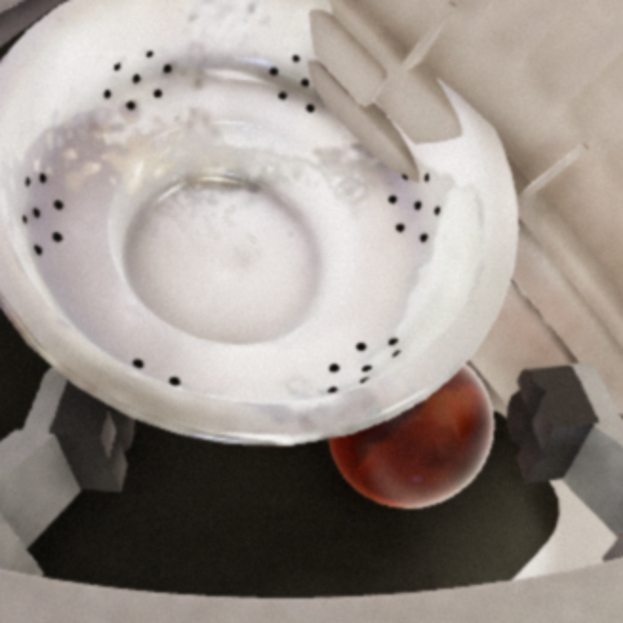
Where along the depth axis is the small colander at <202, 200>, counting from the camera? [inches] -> 5.7 in
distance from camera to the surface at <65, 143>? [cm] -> 11.5 cm
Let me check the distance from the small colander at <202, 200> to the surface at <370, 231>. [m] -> 0.044 m
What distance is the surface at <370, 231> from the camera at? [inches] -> 5.2 in
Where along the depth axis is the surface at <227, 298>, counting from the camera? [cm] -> 13.8 cm
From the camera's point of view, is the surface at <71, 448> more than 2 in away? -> yes
